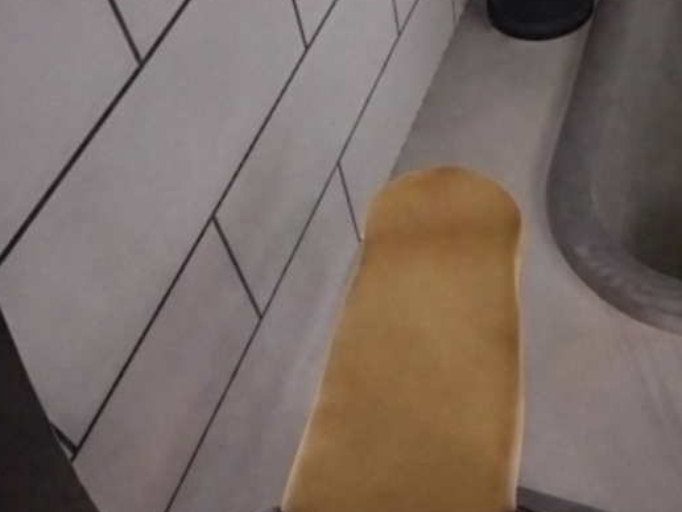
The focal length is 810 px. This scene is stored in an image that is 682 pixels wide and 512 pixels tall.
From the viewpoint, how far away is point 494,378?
0.126 meters

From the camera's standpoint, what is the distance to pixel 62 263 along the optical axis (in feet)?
0.386

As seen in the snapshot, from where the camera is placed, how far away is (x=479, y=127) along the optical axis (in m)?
0.256

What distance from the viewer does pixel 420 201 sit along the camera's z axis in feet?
0.495

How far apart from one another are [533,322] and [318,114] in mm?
77

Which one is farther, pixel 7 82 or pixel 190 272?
pixel 190 272

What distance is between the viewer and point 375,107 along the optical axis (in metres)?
0.228

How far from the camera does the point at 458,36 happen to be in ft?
0.933

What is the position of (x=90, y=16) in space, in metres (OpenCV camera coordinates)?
(-0.035, -0.034, 0.113)

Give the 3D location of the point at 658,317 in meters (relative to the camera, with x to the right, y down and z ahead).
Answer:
(0.078, 0.015, 0.201)

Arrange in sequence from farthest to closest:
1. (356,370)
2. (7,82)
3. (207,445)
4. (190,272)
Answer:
(207,445), (190,272), (356,370), (7,82)

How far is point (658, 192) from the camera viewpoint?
1.004 ft

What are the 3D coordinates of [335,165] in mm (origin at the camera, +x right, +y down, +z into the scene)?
(-1, -23, 208)

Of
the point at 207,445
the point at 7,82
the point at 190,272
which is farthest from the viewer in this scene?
the point at 207,445

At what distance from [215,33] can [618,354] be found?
0.125 metres

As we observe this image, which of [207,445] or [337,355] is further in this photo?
[207,445]

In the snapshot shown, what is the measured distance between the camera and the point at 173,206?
0.466 ft

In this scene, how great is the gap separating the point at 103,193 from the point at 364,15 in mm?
108

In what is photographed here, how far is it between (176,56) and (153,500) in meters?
0.084

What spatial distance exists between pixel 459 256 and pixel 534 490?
2.85 inches

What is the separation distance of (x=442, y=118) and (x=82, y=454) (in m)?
0.168

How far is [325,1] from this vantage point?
18.4 cm
